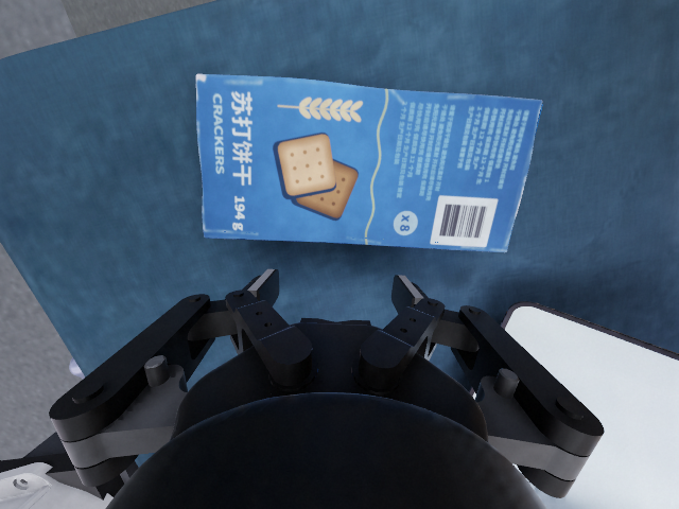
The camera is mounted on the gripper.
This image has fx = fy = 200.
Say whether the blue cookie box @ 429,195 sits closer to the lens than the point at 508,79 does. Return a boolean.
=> true
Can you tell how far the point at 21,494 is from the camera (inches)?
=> 8.6 inches
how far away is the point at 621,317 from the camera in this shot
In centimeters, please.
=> 20.7 centimeters
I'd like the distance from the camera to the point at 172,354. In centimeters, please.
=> 7.2 centimeters
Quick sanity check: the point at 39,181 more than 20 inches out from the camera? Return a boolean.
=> false
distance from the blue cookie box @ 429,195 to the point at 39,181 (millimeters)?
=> 321 millimeters
